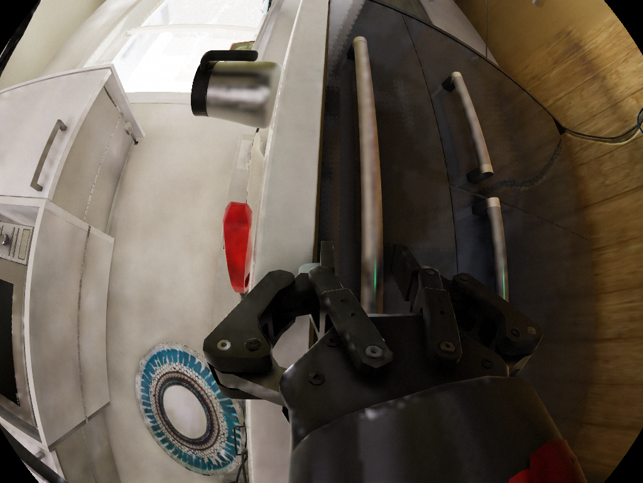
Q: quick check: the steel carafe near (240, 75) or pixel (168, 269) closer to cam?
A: the steel carafe near (240, 75)
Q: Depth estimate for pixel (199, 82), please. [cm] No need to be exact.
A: roughly 39 centimetres
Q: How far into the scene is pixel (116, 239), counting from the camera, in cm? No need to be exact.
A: roughly 67 centimetres
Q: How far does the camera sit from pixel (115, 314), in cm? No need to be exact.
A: roughly 62 centimetres
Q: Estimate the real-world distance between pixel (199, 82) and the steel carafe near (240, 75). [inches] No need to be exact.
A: roughly 3 inches
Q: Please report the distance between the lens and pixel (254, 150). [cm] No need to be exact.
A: roughly 33 centimetres
